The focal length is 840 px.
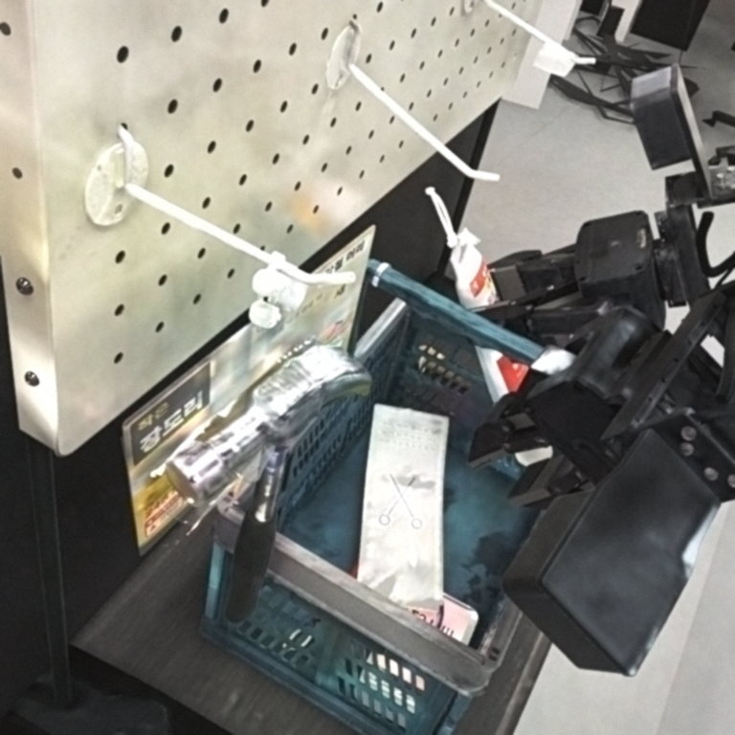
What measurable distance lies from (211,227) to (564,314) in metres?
0.30

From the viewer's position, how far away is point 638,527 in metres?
0.29

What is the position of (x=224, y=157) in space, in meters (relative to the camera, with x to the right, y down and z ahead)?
(-0.065, -0.096, 0.384)

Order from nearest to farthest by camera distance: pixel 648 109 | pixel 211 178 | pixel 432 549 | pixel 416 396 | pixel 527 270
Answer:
pixel 211 178 < pixel 648 109 < pixel 527 270 < pixel 432 549 < pixel 416 396

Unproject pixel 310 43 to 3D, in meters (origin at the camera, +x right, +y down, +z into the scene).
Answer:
(-0.027, -0.155, 0.405)

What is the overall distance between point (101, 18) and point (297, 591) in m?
0.36

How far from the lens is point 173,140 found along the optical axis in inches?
13.48

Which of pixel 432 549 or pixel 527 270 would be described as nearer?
pixel 527 270

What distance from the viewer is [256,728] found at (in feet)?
1.93

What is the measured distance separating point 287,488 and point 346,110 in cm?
29.2

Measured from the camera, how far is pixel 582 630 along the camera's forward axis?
10.81 inches

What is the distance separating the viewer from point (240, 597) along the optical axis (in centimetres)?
48.4

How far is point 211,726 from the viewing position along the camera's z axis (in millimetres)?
576

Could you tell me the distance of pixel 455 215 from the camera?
90.8 cm

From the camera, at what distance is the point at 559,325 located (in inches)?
22.02

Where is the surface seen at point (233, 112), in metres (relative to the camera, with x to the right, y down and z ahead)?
(-0.059, -0.113, 0.373)

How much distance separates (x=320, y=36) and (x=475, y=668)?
13.87 inches

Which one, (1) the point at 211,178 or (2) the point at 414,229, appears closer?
(1) the point at 211,178

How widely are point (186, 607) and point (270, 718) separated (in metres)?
0.11

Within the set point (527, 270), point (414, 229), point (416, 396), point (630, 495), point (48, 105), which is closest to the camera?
point (48, 105)

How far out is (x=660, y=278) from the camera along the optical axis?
54.4 cm

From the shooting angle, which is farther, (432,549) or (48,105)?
(432,549)

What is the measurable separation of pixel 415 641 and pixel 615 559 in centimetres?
24.4
